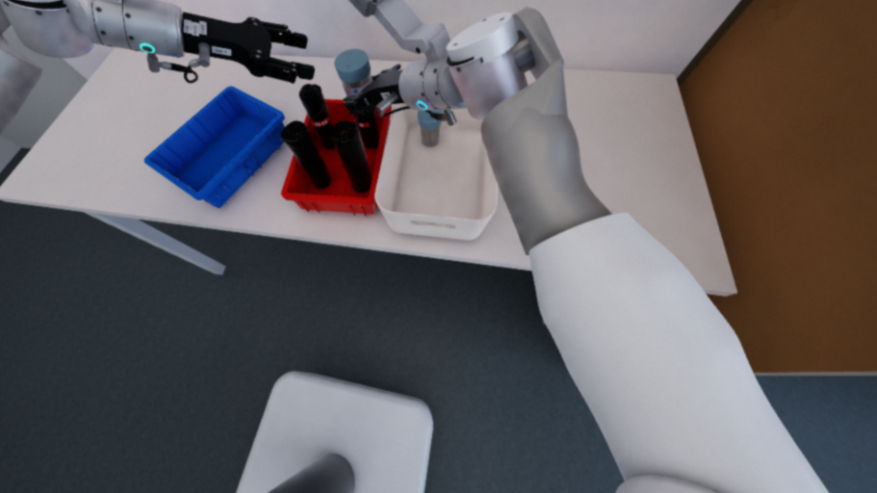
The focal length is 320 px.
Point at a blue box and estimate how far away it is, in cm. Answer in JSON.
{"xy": [222, 166], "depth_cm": 72.0}
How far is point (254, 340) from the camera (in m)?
1.26
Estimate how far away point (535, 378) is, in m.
1.14
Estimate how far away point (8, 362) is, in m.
1.30
